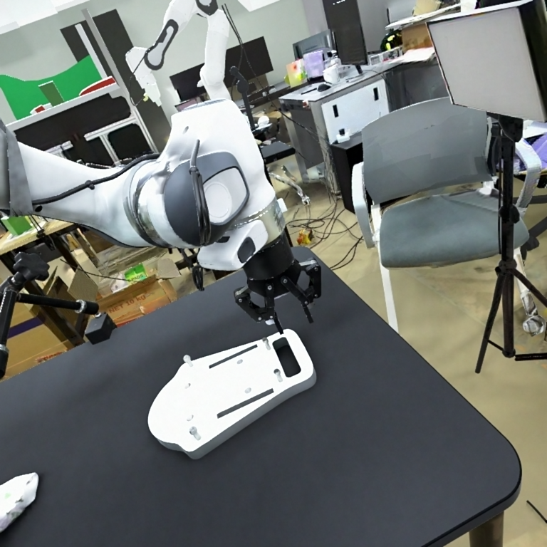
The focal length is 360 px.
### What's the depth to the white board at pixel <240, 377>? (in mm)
603

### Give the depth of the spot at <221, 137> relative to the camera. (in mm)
388

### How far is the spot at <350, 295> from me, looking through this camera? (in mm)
718

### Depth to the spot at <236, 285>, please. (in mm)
892

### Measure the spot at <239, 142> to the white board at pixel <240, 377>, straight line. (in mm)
376

